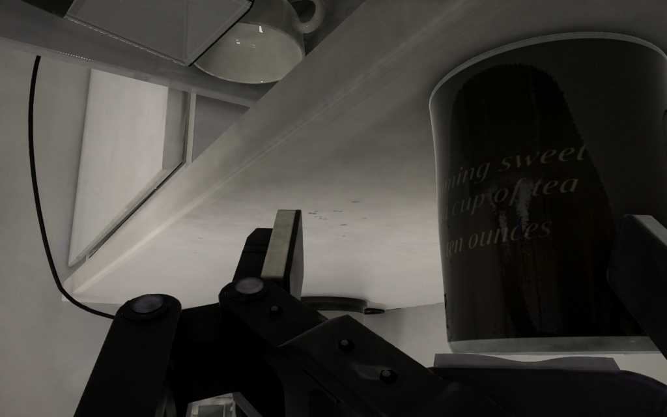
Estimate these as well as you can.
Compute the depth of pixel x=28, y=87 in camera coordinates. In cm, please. approx. 103.2 cm
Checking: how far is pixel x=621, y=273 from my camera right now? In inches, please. approx. 5.9 in
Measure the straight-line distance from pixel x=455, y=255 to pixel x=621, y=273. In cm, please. approx. 5.7 cm
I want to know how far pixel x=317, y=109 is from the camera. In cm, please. approx. 24.6 cm
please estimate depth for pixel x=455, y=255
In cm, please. approx. 19.5 cm
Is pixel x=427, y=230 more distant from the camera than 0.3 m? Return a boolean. true
